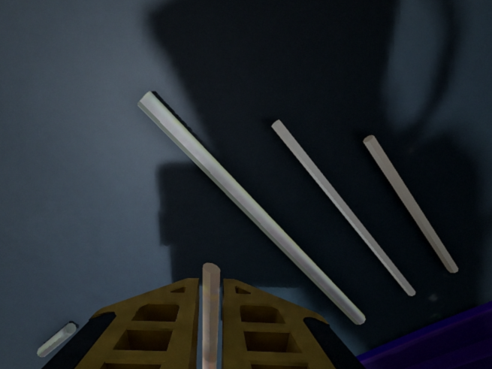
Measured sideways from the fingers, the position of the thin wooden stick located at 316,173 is 4.4 cm to the right.
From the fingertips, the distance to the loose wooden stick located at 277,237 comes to 4.2 cm.
